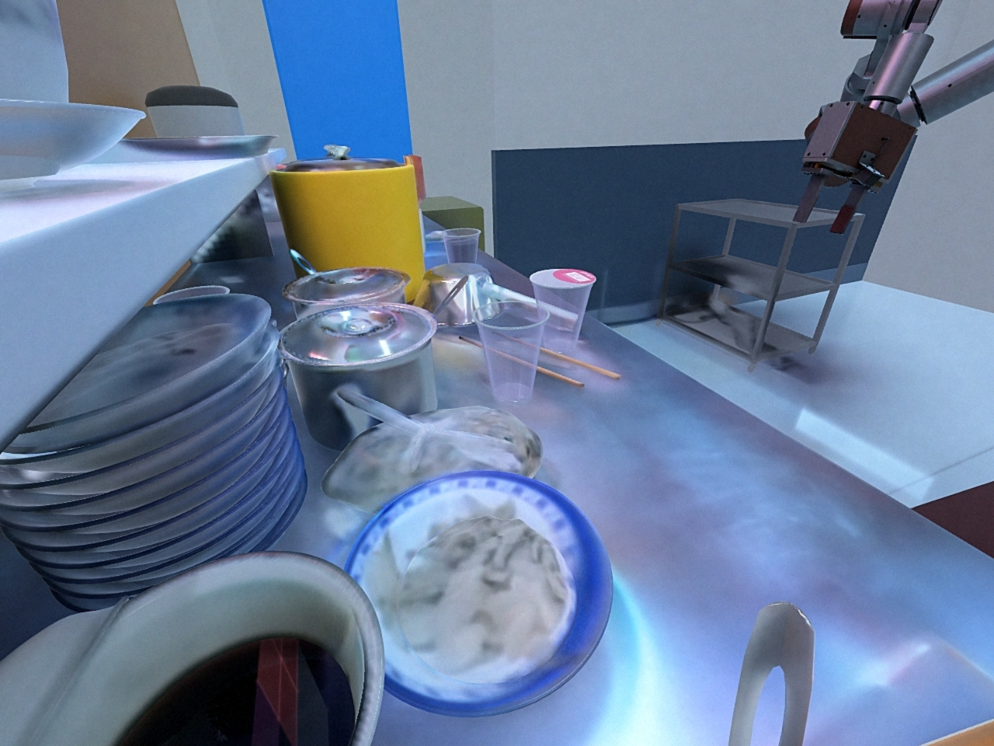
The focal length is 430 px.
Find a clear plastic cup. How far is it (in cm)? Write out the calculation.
Location: (564, 322)
Opposite edges: (563, 268), (563, 352)
Span in pixels = 352 − 268 = 84 px
Physical span ≈ 13.3 cm
Depth = focal length × physical span ÷ span in pixels = 430 × 13.3 ÷ 84 = 68.1 cm
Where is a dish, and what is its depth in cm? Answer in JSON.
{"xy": [76, 134], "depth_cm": 20.1}
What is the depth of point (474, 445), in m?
0.382
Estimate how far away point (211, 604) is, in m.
0.249
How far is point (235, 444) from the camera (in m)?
0.269
